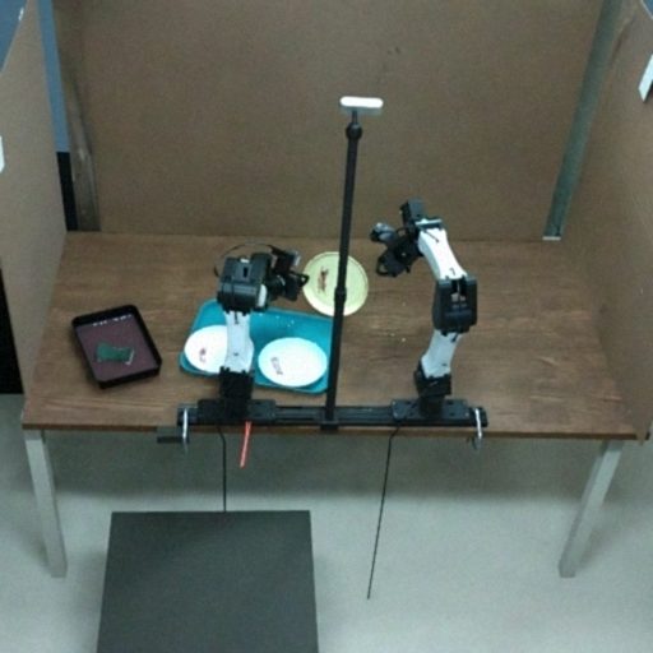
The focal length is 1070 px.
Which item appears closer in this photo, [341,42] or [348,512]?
[341,42]

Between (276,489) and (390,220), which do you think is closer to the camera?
(390,220)

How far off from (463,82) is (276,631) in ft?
5.113

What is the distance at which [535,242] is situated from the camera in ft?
11.042

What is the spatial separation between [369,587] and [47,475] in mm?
993

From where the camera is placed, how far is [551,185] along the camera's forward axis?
10.583ft

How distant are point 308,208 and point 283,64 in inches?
19.32

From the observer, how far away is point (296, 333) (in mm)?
2982

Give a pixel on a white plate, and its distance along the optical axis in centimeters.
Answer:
(293, 370), 286.5 centimeters

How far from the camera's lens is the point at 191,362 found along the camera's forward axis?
2835mm

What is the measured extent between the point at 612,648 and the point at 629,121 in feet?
5.017

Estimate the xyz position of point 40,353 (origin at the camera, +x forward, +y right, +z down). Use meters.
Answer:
(2.864, -0.770, 0.074)

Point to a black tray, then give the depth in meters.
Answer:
(120, 327), 2.947 meters

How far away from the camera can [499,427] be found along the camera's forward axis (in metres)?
2.769

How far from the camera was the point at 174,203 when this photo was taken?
10.518 feet

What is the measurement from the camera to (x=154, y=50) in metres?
2.864

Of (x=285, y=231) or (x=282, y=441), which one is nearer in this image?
(x=285, y=231)

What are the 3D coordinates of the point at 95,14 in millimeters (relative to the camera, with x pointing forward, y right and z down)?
(2787, -606, -816)

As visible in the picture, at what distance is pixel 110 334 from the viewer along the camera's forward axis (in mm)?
2922
